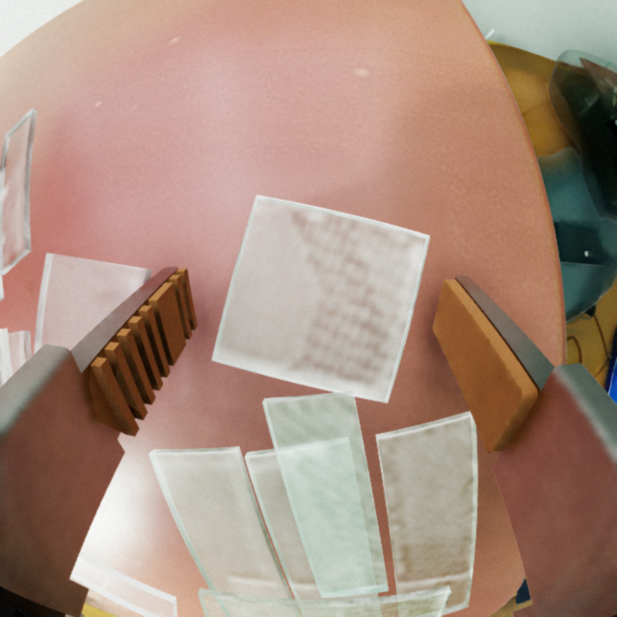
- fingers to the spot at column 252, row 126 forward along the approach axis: 4.0 centimeters
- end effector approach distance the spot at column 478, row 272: 1.7 centimeters
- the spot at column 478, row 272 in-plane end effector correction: 4.9 centimeters right and 0.2 centimeters up
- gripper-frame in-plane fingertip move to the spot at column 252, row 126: 2.1 centimeters left and 4.1 centimeters up
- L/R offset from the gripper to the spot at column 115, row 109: 8.1 centimeters left
